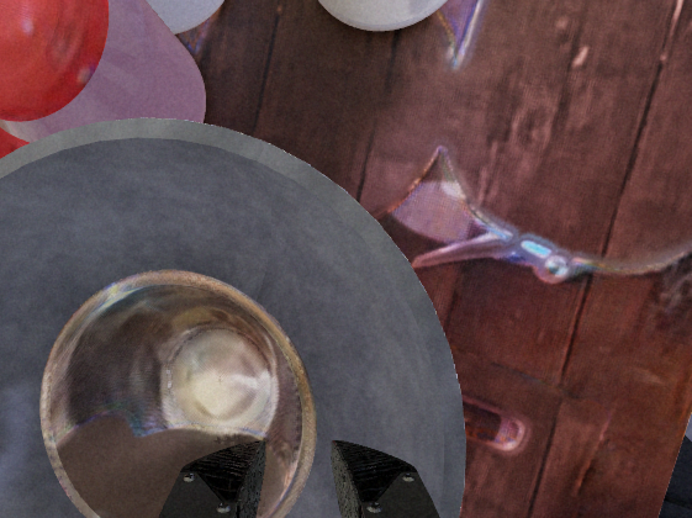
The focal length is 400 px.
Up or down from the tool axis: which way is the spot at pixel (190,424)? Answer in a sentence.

For pointing at the spot at pixel (190,424), the required vertical shift in the gripper's own frame is down.

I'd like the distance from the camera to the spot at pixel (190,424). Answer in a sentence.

The distance from the camera to the spot at pixel (190,424) is 0.331 m.

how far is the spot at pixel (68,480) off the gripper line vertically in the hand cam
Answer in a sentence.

Seen from the wrist camera, the spot at pixel (68,480) sits off the gripper axis vertically, at 0.046 m down.

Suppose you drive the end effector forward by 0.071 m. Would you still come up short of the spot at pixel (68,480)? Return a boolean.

false

